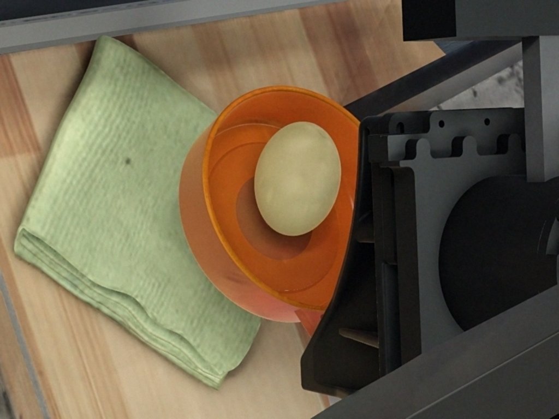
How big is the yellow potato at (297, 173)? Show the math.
Actual span ≈ 4.4 cm
Edges: (297, 122), (297, 235)
Span in pixels = 235 - 122 = 113 px
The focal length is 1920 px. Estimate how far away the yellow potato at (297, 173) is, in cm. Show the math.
Depth = focal length · actual span / span in pixels = 1920 · 4.4 / 113 = 74.8 cm
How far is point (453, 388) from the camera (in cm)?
26.8
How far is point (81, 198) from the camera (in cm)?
74.5
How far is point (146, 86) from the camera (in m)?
0.780
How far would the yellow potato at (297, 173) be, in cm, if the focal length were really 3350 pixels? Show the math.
Depth = focal length · actual span / span in pixels = 3350 · 4.4 / 113 = 130.4 cm
